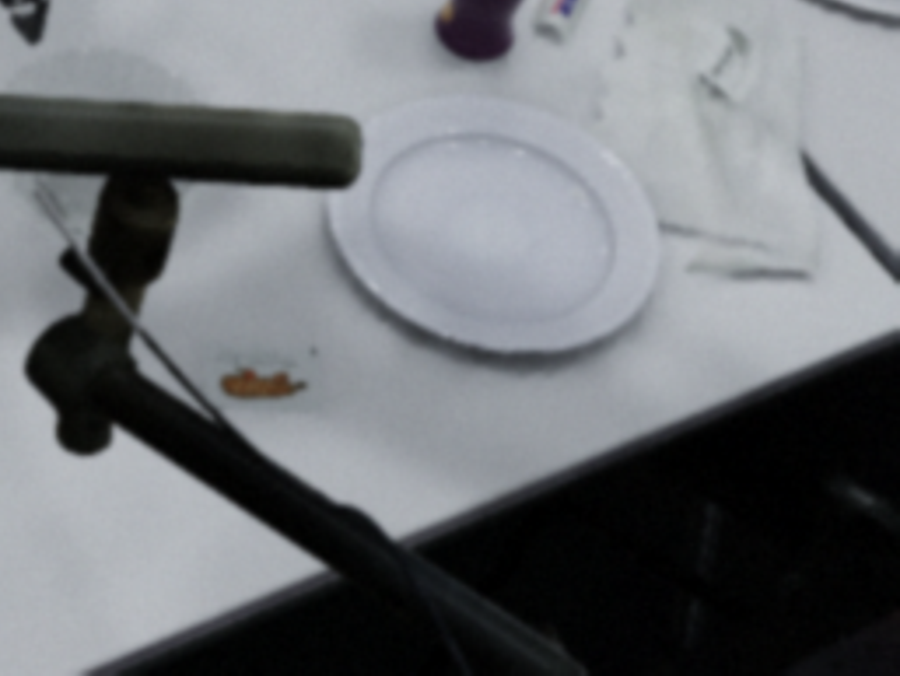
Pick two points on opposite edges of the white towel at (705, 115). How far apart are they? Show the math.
Actual size ≈ 12.0 cm
Edge pixels: (603, 115), (801, 115)
Apparent size = 801 − 603 = 198 px
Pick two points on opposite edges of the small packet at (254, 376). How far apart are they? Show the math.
Actual size ≈ 6.3 cm
Edge pixels: (203, 373), (318, 381)
Apparent size = √((318 − 203)² + (381 − 373)²) = 115 px
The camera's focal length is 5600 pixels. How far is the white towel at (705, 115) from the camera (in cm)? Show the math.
Distance from the camera = focal length × actual size ÷ apparent size = 5600 × 12.0 ÷ 198 = 339.4 cm
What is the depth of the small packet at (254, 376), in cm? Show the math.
Distance from the camera = focal length × actual size ÷ apparent size = 5600 × 6.3 ÷ 115 = 306.8 cm
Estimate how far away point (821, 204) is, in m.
3.188
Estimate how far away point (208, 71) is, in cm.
318.4
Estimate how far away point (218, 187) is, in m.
3.123
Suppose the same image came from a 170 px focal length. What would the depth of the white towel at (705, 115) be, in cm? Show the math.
Distance from the camera = focal length × actual size ÷ apparent size = 170 × 12.0 ÷ 198 = 10.3 cm
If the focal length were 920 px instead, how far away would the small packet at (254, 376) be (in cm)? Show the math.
Distance from the camera = focal length × actual size ÷ apparent size = 920 × 6.3 ÷ 115 = 50.4 cm
